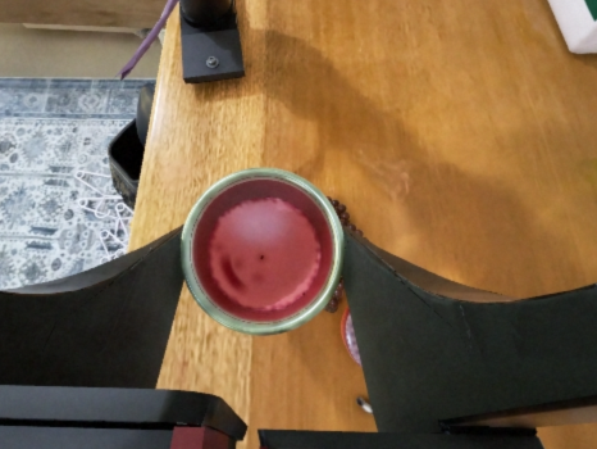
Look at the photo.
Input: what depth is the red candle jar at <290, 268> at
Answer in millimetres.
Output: 186 millimetres.
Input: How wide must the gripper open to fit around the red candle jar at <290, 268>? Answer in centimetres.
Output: 7.2 centimetres.
